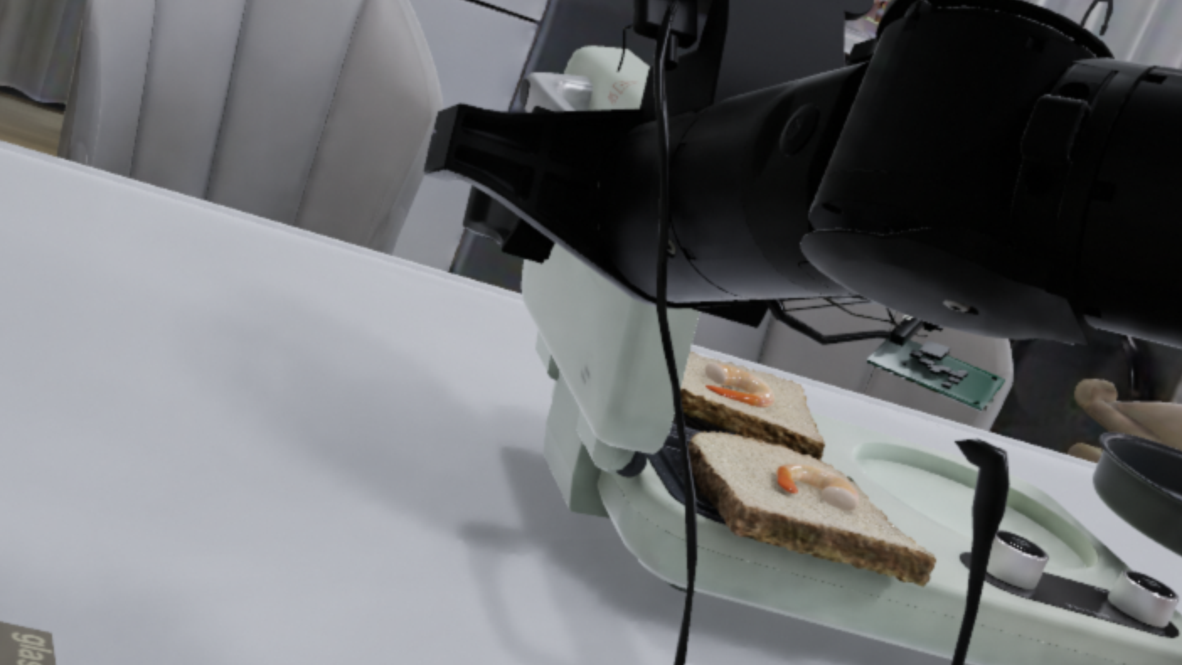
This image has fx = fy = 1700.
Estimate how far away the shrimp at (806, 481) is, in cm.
87.0
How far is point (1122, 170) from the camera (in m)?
0.34
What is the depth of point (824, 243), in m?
0.38
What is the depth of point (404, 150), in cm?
214.3
